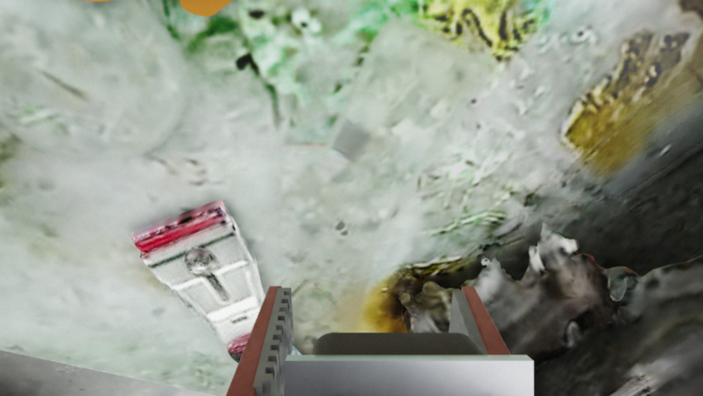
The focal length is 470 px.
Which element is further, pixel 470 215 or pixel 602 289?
pixel 470 215

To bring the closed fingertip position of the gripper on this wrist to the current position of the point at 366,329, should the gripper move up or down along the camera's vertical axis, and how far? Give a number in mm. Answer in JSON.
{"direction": "down", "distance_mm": 35}

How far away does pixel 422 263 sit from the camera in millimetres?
231

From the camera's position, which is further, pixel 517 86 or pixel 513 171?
pixel 513 171

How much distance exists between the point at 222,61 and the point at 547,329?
16.8cm

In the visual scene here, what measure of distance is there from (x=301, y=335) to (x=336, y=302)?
0.03 meters

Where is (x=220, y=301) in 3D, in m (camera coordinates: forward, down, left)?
(0.203, 0.045, 0.057)

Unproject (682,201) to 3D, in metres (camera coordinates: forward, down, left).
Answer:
(0.244, 0.002, -0.173)

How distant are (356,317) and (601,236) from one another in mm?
137

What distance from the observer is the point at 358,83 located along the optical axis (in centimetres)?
16.7

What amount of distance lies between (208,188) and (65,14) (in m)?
0.07

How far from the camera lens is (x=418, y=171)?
0.20 metres

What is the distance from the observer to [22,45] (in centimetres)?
13.8

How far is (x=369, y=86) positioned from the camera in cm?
16.9

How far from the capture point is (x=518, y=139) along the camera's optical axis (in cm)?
19.8

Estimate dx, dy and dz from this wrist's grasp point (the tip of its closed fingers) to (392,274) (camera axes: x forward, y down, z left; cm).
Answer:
(8.3, 0.1, -1.4)

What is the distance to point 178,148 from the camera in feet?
0.55

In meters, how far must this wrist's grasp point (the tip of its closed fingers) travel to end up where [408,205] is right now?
0.07

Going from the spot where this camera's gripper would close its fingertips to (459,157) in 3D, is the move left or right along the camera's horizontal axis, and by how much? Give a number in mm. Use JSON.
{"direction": "right", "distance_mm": 39}

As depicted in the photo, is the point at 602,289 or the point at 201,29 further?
the point at 602,289

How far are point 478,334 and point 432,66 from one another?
95 millimetres

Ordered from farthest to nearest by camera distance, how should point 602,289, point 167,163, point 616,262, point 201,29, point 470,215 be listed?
point 616,262 > point 470,215 > point 602,289 > point 167,163 > point 201,29

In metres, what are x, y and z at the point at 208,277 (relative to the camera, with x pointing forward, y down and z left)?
(0.196, 0.033, 0.060)

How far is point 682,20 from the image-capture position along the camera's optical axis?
0.18 metres

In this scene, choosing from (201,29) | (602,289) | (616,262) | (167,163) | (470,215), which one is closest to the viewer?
(201,29)

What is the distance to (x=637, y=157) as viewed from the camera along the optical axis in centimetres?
21.8
